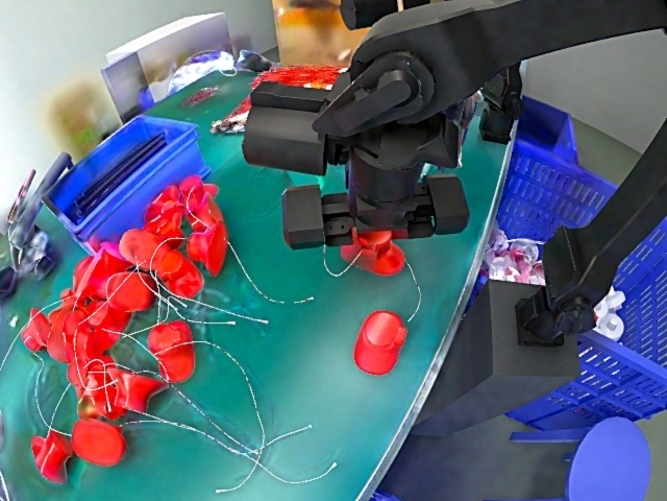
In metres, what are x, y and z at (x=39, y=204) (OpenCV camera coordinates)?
(-0.597, -0.094, 0.452)

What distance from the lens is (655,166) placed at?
0.151 metres

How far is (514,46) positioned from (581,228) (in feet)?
0.686

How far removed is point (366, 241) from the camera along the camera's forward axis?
37.2 centimetres

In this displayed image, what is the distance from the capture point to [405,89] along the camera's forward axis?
0.141 metres

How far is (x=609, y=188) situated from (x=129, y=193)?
1.226 metres

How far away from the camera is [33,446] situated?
0.224 m

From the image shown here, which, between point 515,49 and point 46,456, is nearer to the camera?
point 515,49

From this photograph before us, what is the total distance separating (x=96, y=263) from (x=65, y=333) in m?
0.106

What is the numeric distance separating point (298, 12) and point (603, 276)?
2.943ft

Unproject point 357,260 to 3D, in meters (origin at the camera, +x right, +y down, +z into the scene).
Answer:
(0.030, 0.012, 0.397)

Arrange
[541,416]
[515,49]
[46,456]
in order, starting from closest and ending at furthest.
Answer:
[515,49] < [46,456] < [541,416]

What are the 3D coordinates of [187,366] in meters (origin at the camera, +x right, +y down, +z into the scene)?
(-0.179, 0.142, 0.347)

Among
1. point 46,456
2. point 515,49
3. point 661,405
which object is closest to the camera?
point 515,49

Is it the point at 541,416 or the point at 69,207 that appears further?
the point at 541,416

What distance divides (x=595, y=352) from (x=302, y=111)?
28.05 inches

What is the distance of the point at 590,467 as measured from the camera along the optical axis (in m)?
0.434

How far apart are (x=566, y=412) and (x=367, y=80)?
1.060m

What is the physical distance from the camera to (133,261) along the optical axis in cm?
40.6

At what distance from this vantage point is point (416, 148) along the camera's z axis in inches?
7.45

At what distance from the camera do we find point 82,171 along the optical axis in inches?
19.27

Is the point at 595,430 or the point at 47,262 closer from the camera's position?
the point at 47,262

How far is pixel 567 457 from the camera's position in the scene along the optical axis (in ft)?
2.477
